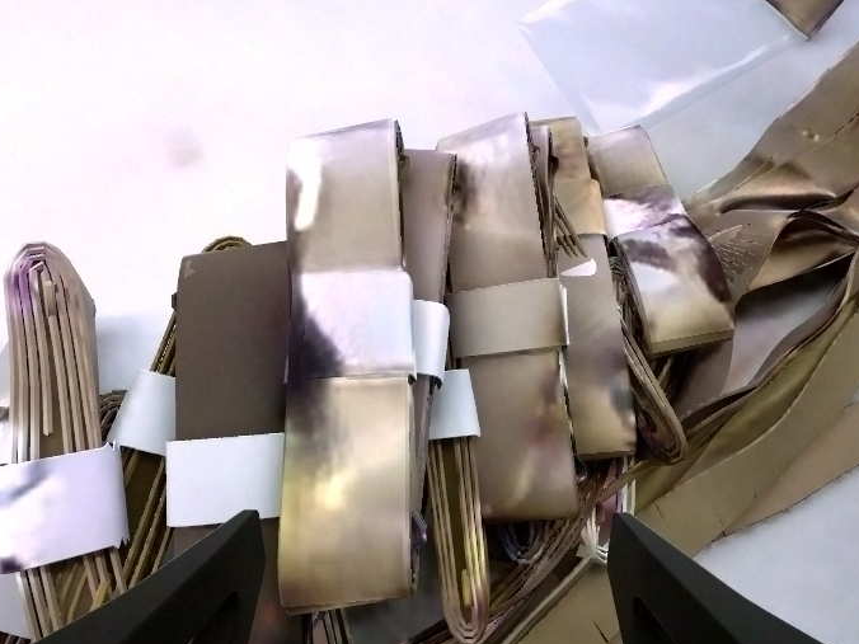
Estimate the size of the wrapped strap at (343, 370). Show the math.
True size ≈ 18.0 cm
Opposite edges: (333, 129), (354, 605)
Size in pixels = sqrt((354 - 333)^2 + (605 - 129)^2) = 476 px
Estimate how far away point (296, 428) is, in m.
0.202
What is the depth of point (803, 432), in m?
0.378
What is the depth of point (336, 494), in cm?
19.2
